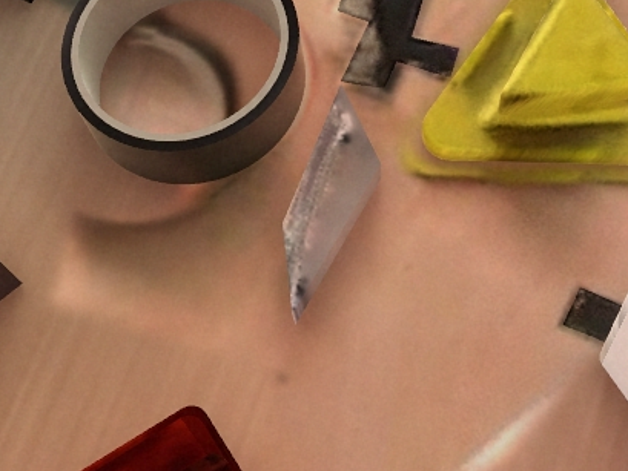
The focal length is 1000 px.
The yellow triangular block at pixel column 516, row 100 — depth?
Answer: approximately 364mm
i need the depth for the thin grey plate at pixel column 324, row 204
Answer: approximately 362mm
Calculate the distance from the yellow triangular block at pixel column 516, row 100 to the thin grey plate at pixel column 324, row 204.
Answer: approximately 77mm
